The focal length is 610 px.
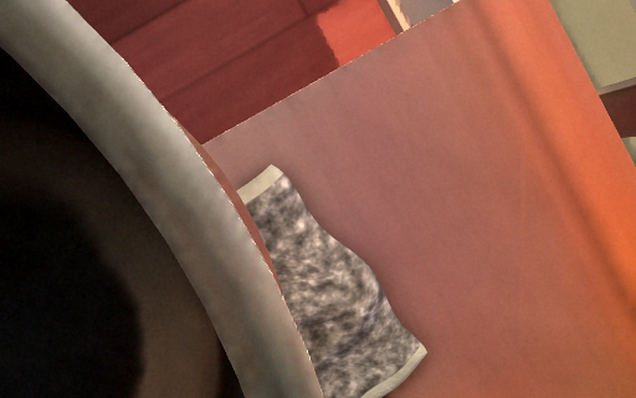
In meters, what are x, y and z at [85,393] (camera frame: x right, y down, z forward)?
(-0.081, 0.067, 0.213)

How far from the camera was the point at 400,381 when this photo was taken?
0.326 m

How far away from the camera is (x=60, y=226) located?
0.210m

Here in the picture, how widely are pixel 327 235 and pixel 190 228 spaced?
24.9 centimetres

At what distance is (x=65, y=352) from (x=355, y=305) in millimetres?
147

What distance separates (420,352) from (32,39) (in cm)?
28.5

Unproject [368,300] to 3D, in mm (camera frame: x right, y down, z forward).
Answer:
(25, 51, 312)

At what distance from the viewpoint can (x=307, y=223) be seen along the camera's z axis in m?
0.320

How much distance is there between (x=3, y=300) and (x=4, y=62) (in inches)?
3.14

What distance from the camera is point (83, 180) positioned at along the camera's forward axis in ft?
0.684

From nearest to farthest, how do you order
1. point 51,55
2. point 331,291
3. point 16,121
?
point 51,55 < point 16,121 < point 331,291

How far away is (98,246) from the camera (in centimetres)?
21.0

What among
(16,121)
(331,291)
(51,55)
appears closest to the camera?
(51,55)

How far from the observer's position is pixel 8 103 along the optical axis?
0.660 ft

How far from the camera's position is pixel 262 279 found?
0.074 metres

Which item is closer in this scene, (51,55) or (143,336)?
(51,55)

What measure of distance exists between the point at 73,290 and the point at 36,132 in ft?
0.179

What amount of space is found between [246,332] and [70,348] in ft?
0.527

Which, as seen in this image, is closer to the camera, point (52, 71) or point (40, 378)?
point (52, 71)

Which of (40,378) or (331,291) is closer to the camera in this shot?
(40,378)

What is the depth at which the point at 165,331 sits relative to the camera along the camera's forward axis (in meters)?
0.213

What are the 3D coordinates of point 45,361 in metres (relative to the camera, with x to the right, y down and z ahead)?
(-0.094, 0.056, 0.212)

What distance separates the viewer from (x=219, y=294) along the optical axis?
7.5 centimetres
